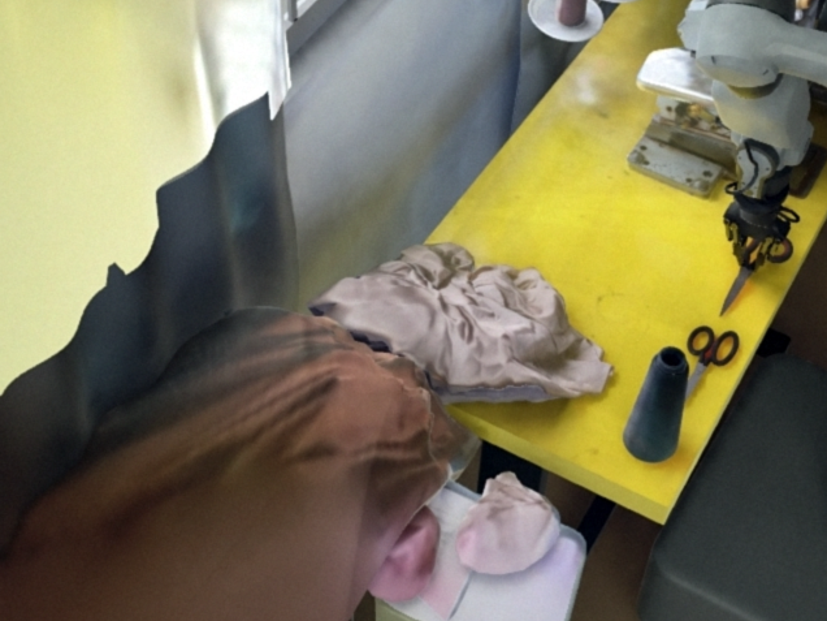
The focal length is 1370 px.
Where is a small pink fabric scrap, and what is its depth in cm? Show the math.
Position in the image: (527, 517)
Opposite edges: (469, 506), (543, 554)
Apparent size = sqrt((543 - 469)**2 + (554 - 506)**2) = 88 px
Physical size ~ 10.7 cm
Distance = focal length * physical size / apparent size = 1370 * 10.7 / 88 = 166.6 cm
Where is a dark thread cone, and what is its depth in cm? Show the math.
Position in the image: (657, 414)
Opposite edges: (637, 395), (682, 413)
Apparent size = sqrt((682 - 637)**2 + (413 - 395)**2) = 48 px
Physical size ~ 6.1 cm
Distance = focal length * physical size / apparent size = 1370 * 6.1 / 48 = 174.1 cm
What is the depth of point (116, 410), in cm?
164.8
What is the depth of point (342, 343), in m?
1.74
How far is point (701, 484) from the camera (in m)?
2.36
